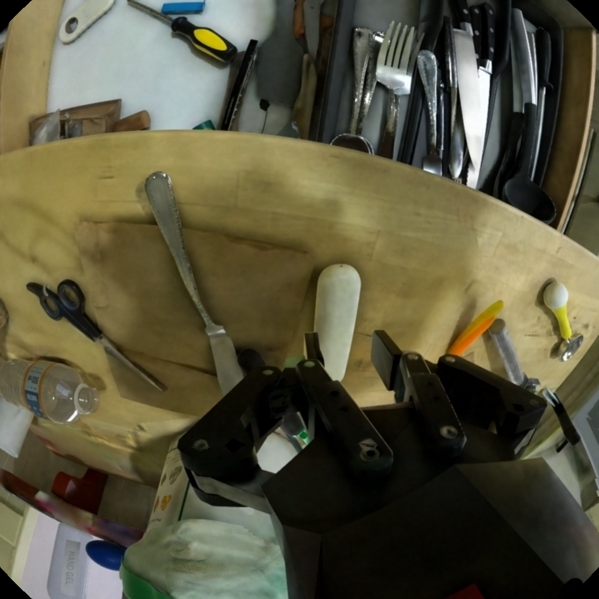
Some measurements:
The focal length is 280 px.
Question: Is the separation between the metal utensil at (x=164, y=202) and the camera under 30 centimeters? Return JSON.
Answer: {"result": true}

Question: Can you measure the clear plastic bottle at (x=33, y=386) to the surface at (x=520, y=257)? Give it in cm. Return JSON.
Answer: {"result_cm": 47.4}

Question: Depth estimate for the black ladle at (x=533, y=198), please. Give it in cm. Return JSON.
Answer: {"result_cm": 27.8}

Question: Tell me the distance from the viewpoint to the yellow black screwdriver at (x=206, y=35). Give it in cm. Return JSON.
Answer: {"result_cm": 19.2}

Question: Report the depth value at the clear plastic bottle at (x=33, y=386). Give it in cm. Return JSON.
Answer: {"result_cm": 17.7}

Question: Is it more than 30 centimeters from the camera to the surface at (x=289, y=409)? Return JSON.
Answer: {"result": false}

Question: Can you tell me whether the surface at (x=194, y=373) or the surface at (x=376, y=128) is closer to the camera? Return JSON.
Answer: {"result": "surface at (x=194, y=373)"}

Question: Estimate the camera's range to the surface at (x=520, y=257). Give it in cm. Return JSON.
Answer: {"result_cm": 18.1}

